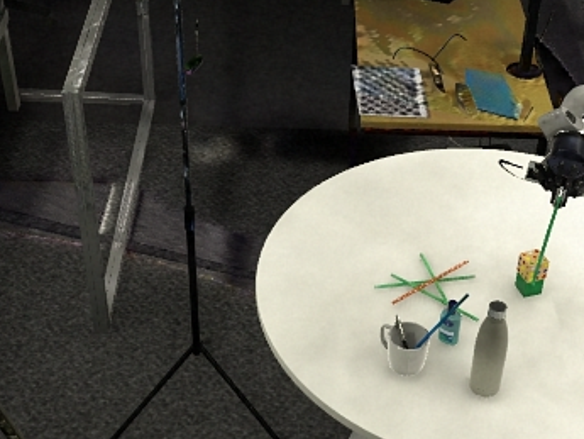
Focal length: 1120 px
Depth of the surface at (134,373) from the viewer in m? The surface at (134,373) has a depth from the camera of 3.52 m.
Depth of the grey bottle near (490,373) from the viewer in m? The grey bottle near (490,373) has a depth from the camera of 2.40 m.
Depth of the white mug near (410,360) from the viewer in m? The white mug near (410,360) has a depth from the camera of 2.45 m.
Depth of the surface at (359,100) from the viewer in m? The surface at (359,100) has a depth from the camera of 3.43 m.
Depth of the surface at (417,99) from the viewer in m? The surface at (417,99) has a depth from the camera of 3.44 m.
Depth of the surface at (314,265) from the viewer in m? The surface at (314,265) has a depth from the camera of 2.81 m.
